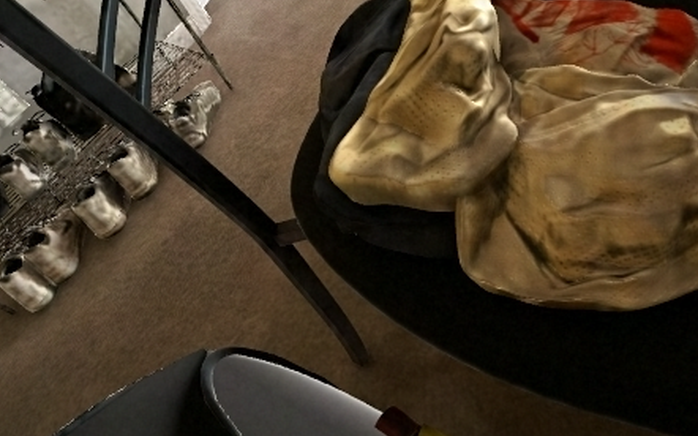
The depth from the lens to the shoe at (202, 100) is 145.6 centimetres.
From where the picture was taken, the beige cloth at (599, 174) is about 29.5 centimetres away.
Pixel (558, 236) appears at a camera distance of 31.2 centimetres.
